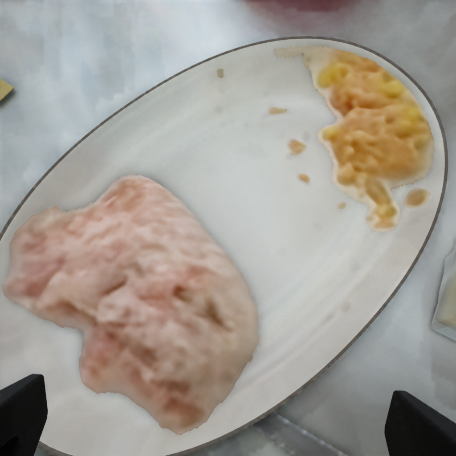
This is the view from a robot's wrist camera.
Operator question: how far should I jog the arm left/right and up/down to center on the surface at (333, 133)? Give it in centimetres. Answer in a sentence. I'd say 7.3 cm right and 4.0 cm up.
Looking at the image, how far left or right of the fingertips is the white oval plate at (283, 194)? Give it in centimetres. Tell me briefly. Around 3.7 cm right.
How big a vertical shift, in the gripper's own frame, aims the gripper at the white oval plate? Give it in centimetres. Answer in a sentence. Moving 0.4 cm up aligns it.
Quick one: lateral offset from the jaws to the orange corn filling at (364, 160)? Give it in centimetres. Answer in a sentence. It's 9.1 cm right.
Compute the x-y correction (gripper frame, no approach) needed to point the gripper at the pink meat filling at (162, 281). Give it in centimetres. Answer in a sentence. Aligning the claw with the pink meat filling at (162, 281) in the gripper's own frame takes 3.5 cm left and 2.7 cm down.
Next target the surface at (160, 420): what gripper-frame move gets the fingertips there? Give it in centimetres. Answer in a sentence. Travel 3.2 cm left, 8.5 cm down and 7.8 cm forward.
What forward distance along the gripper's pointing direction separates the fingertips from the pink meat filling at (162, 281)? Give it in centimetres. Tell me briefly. 11.8 cm.
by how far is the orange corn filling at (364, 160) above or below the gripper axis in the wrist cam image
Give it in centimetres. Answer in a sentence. I'd say 2.4 cm up.
